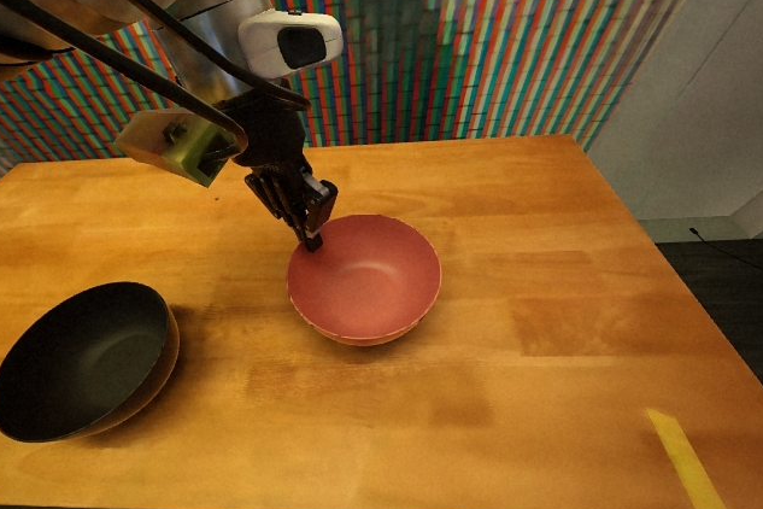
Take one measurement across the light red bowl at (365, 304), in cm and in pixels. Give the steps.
Physical span ≈ 16.8 cm
Opposite edges: (313, 327), (413, 228)
Span in the image = √((413 − 313)² + (327 − 228)²) = 141 px
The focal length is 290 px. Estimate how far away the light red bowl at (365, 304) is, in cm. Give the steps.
Depth = focal length × physical span ÷ span in the image = 290 × 16.8 ÷ 141 = 34.6 cm
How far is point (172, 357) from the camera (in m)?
0.32
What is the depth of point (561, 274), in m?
0.39
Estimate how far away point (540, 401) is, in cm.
30.6
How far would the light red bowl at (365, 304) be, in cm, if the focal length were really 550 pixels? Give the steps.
Depth = focal length × physical span ÷ span in the image = 550 × 16.8 ÷ 141 = 65.5 cm
